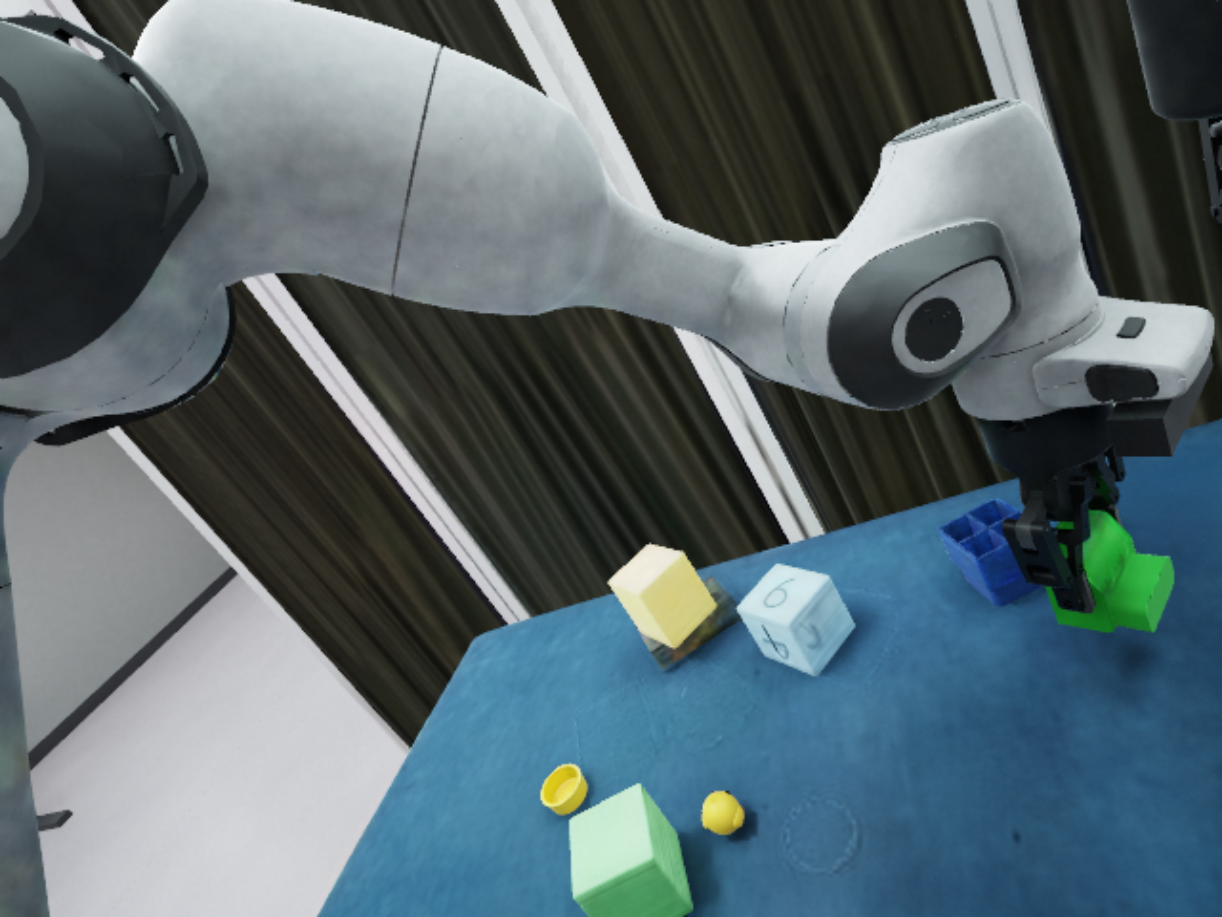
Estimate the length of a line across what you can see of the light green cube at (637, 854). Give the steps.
Actual span ≈ 9.4 cm
Edge pixels: (571, 867), (679, 846)
Span in the image = √((679 - 571)² + (867 - 846)²) = 110 px
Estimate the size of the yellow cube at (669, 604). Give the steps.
Actual span ≈ 10.3 cm
Edge pixels: (637, 556), (689, 634)
Span in the image = √((689 - 637)² + (634 - 556)²) = 94 px
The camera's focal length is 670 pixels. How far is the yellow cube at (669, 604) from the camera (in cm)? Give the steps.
Distance from the camera = focal length × actual span / span in the image = 670 × 10.3 / 94 = 73.4 cm
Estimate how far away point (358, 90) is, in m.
0.25
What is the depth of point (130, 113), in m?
0.21
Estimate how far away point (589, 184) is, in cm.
30.5
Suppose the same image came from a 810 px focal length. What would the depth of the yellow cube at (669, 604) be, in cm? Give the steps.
Distance from the camera = focal length × actual span / span in the image = 810 × 10.3 / 94 = 88.8 cm
